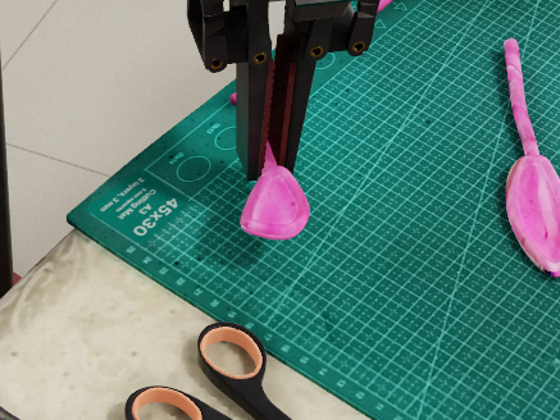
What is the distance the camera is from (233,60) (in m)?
0.672

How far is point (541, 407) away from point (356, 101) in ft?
0.683

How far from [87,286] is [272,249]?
89 millimetres

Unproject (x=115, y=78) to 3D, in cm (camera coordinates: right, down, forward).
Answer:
(-20.5, -16.4, 192.3)

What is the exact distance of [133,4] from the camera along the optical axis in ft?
6.656

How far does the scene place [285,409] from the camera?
670 millimetres

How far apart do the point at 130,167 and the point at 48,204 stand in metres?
1.018

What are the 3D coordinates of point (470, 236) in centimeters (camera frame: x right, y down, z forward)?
(9.2, 1.3, 74.8)

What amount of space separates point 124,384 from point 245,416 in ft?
0.179

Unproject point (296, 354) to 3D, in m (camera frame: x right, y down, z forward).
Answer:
(0.007, 0.064, 0.688)

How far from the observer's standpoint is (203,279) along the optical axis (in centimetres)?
71.4

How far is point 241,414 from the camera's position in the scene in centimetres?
66.6

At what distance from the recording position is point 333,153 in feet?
2.562

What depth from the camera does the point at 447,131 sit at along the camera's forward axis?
0.799 meters

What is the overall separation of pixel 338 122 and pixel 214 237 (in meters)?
0.106

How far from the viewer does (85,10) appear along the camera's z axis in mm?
2011

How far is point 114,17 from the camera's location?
79.01 inches
